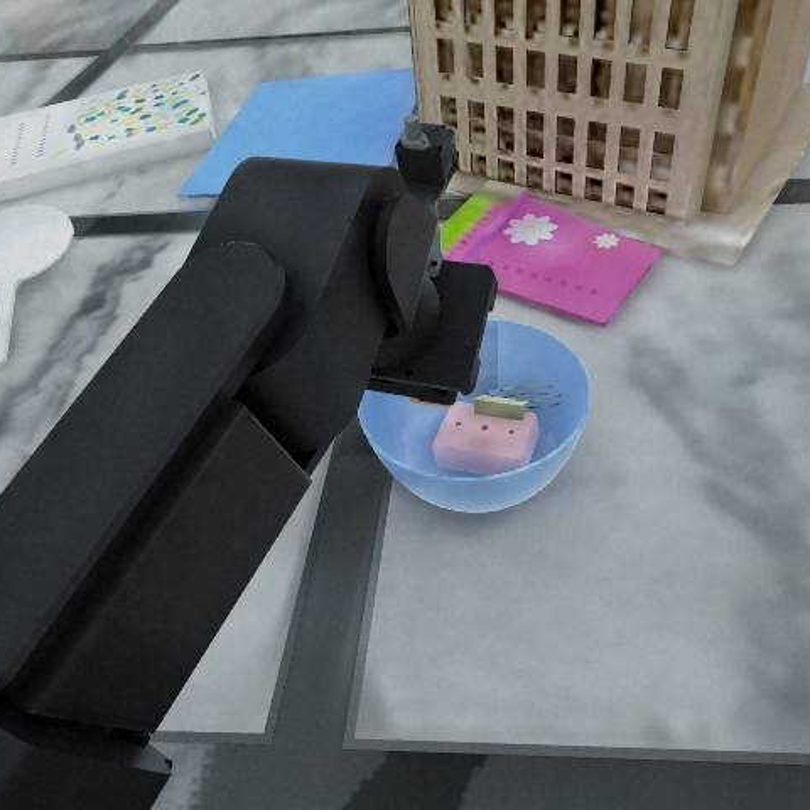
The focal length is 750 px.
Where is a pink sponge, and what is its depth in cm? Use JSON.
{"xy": [493, 442], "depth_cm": 50.0}
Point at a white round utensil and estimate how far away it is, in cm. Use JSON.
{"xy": [5, 252], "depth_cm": 77.9}
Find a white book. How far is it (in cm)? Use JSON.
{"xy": [66, 135], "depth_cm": 95.2}
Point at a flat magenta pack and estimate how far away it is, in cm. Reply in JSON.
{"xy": [550, 238], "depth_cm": 70.8}
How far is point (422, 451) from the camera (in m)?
0.533
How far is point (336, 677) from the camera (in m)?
0.425
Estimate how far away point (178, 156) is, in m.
0.935
